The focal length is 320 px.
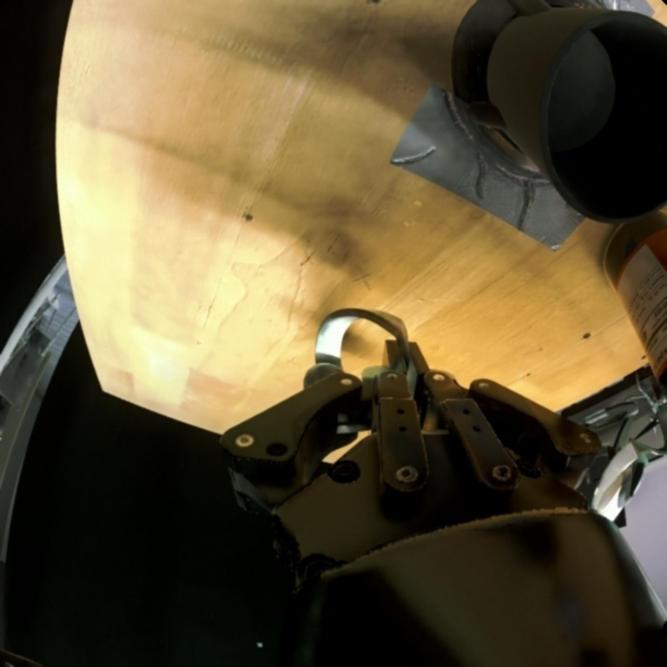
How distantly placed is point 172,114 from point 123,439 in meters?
0.561

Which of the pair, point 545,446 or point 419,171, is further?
point 419,171

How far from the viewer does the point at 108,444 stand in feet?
1.535

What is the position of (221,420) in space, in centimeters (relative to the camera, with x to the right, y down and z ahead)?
(-17.7, 13.8, 47.4)

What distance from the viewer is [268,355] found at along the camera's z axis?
0.302 metres

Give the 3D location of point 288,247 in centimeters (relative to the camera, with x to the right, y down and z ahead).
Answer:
(-2.8, -5.4, 19.7)

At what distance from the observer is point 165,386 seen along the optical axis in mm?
395

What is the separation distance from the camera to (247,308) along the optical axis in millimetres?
249

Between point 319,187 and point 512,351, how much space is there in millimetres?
222

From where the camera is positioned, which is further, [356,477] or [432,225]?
[432,225]

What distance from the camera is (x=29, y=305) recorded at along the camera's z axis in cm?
54.0

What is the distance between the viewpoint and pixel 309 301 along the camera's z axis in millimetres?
237

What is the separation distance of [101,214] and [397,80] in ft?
0.673

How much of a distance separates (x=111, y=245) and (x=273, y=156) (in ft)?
0.490

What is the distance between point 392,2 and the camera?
8.0cm

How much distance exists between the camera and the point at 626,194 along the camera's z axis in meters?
0.084

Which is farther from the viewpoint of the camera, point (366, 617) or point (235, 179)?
point (235, 179)
